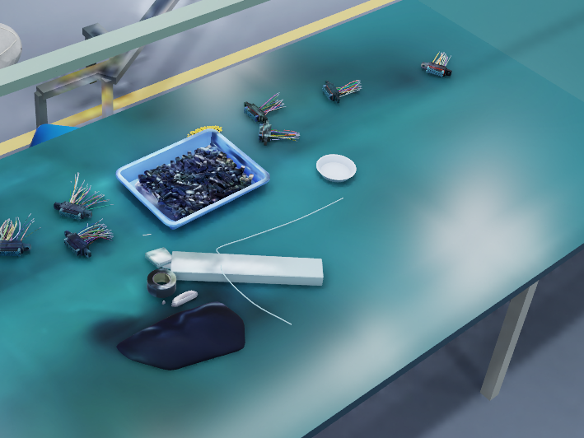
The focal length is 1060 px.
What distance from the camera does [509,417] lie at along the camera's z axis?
3.116 metres

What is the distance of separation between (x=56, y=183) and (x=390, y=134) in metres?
0.900

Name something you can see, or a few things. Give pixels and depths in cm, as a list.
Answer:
- white dish (335, 170): 274.1 cm
- connector (72, 239): 242.4 cm
- long white carton (288, 272): 240.9 cm

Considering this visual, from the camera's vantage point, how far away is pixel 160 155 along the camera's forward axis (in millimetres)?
2667

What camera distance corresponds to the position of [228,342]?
2.257 m

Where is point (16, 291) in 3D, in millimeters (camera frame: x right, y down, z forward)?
(-599, 156, 2326)

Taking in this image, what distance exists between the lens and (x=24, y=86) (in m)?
1.636

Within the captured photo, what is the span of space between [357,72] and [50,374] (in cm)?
137.2

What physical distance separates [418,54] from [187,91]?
74.1cm

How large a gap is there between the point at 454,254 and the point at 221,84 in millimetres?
867

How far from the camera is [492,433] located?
10.065ft

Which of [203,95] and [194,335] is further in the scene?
[203,95]

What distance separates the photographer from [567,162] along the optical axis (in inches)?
113.13

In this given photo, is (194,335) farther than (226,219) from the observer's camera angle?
No

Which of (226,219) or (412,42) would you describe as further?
(412,42)

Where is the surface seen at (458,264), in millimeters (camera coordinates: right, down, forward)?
(398, 109, 2527)

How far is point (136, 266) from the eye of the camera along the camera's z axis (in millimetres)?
2417

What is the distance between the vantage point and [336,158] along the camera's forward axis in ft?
9.071
